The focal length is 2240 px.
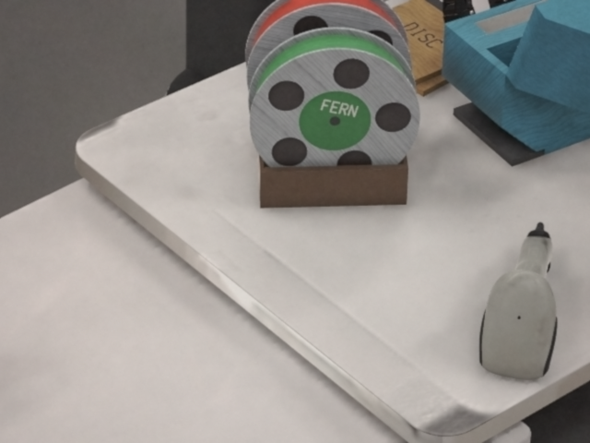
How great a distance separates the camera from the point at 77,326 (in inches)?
86.48

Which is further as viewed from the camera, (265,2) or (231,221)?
(265,2)

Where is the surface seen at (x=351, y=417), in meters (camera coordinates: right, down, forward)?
(0.053, 0.183, 2.095)

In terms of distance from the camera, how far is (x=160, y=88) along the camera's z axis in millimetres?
3787

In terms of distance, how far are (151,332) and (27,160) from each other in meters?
1.477

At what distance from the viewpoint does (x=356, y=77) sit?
2.197m

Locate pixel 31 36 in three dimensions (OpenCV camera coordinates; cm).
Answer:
(-46.0, -32.3, 391.2)

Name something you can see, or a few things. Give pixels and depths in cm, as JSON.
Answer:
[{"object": "cradle", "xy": [388, 183], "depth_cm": 226.7}, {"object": "green reel", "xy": [335, 91], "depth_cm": 220.6}]

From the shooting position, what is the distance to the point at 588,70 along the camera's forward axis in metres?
2.200

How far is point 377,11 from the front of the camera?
2.277 metres

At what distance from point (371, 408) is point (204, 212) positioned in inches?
12.55

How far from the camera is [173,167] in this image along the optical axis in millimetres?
2334

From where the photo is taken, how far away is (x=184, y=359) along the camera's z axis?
215.9 cm

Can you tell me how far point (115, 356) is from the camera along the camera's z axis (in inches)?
85.08

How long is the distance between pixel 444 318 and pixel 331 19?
333 mm

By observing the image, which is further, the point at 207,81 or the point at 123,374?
the point at 207,81

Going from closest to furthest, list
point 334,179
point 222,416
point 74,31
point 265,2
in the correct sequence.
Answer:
point 222,416, point 334,179, point 265,2, point 74,31

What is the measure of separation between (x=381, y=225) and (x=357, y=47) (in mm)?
187
